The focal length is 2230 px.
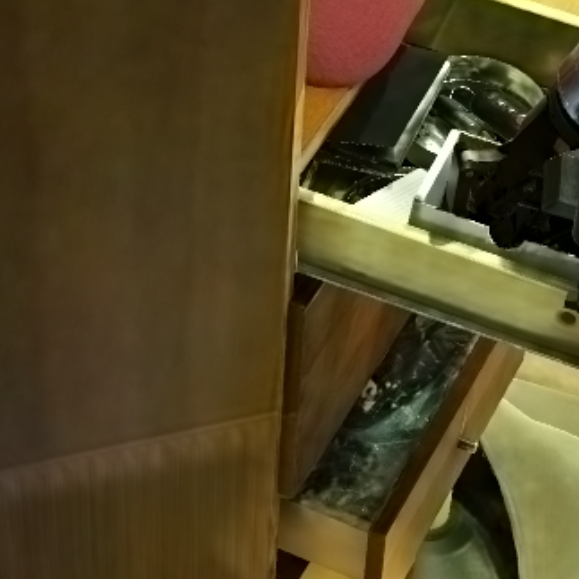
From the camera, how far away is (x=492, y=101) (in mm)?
1816

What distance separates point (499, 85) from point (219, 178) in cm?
33.5

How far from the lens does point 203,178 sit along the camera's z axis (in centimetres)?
163.6

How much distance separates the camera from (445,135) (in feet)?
5.906

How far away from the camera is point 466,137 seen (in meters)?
1.674

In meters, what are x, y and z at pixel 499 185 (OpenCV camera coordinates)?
(0.154, -0.076, 1.636)

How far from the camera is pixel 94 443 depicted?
1904 millimetres

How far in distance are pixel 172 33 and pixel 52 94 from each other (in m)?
0.136

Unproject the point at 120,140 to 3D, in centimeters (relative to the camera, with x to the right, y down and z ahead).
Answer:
(-12.4, -10.9, 164.9)

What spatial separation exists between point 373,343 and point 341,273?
243 mm

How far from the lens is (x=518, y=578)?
2.649 meters

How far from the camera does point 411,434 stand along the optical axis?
1951 mm

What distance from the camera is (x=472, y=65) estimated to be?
6.086 feet

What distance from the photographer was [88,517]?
6.490 ft

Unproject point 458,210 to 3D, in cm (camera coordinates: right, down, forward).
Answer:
(12.2, -5.7, 162.0)
